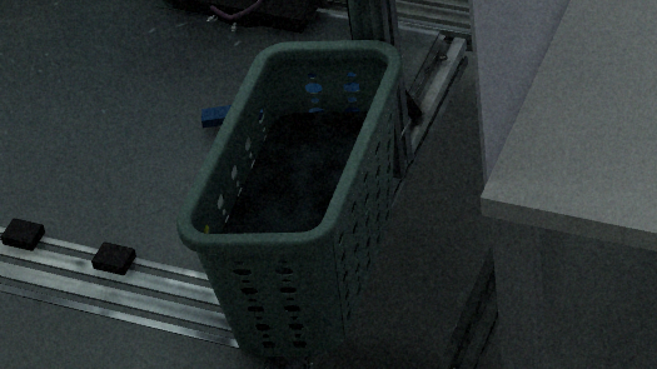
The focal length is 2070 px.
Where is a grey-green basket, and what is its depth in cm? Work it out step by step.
Pixel: (318, 189)
Opposite edges: (236, 342), (354, 40)
Span in pixels = √((354 - 236)² + (342 - 40)²) = 324 px
Real span ≈ 34.9 cm
Distance from the camera = focal length · real span / span in pixels = 2070 · 34.9 / 324 = 223.0 cm
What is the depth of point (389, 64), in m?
2.230
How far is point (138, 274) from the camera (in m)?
2.317
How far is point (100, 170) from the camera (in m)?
2.445
